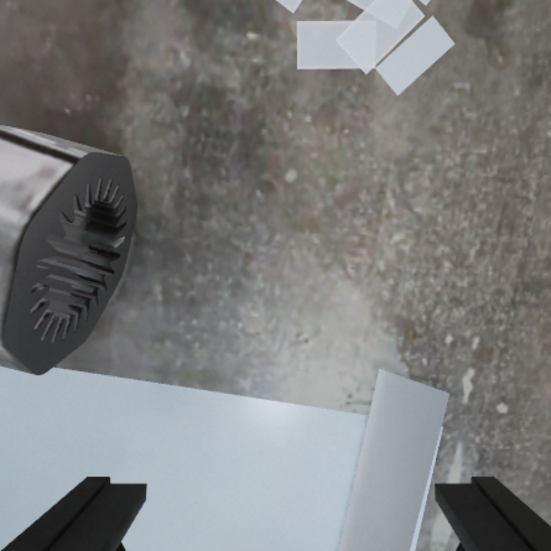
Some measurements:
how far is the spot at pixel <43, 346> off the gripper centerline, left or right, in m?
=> left by 0.101 m
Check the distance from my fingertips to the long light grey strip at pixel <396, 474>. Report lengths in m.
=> 0.196 m
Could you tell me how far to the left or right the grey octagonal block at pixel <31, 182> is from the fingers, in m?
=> left by 0.091 m
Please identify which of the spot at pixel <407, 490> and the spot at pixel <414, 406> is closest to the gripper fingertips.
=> the spot at pixel <414, 406>
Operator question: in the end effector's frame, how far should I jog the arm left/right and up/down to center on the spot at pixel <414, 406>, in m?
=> right by 0.073 m, down by 0.029 m
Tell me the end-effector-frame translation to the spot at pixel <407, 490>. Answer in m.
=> right by 0.072 m, down by 0.084 m, forward by 0.172 m
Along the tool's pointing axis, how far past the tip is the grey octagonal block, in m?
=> 0.050 m
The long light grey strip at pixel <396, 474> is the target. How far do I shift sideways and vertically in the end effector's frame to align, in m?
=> right by 0.064 m, down by 0.073 m
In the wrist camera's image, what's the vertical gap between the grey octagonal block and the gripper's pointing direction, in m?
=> up by 0.082 m
